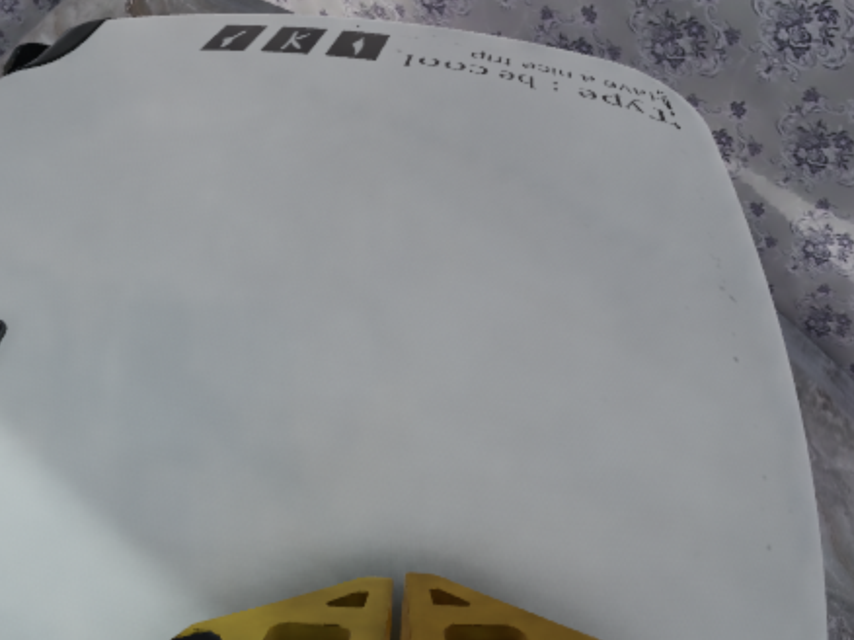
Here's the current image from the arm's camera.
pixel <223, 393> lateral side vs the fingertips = Left.
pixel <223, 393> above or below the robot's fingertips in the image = Above.
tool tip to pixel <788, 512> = 9.2 cm.
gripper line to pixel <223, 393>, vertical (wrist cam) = Up: 2.2 cm.
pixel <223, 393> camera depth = 11.9 cm.
